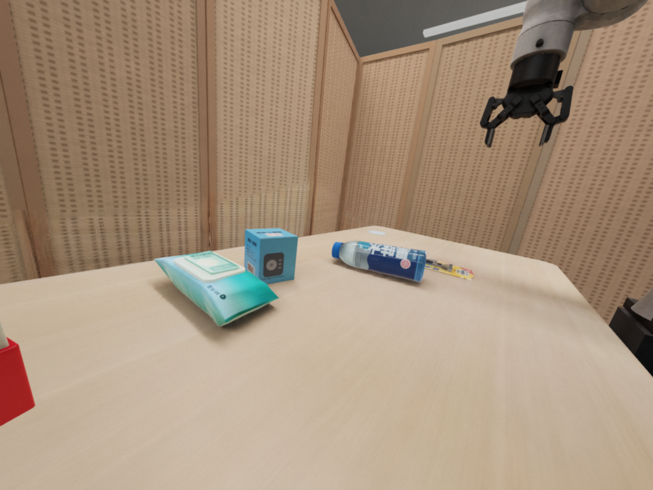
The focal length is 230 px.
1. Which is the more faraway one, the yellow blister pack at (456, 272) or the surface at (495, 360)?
The yellow blister pack at (456, 272)
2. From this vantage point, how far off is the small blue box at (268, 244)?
38 centimeters
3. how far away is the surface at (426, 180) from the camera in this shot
138 centimeters
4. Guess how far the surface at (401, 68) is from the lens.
138 centimeters
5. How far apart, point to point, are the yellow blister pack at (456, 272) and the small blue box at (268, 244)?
47 centimeters
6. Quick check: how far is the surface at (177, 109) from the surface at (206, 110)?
10 centimeters
